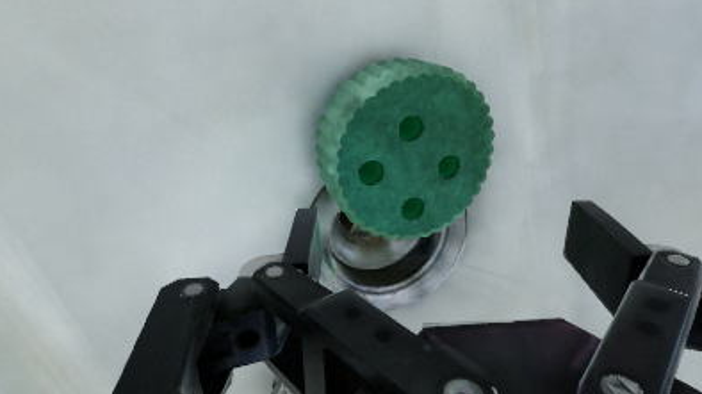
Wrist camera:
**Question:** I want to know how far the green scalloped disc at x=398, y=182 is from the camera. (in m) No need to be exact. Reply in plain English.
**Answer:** From the viewpoint of this photo, the green scalloped disc at x=398, y=182 is 0.25 m away.

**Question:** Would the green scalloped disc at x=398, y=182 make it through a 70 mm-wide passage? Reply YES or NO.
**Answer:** NO.

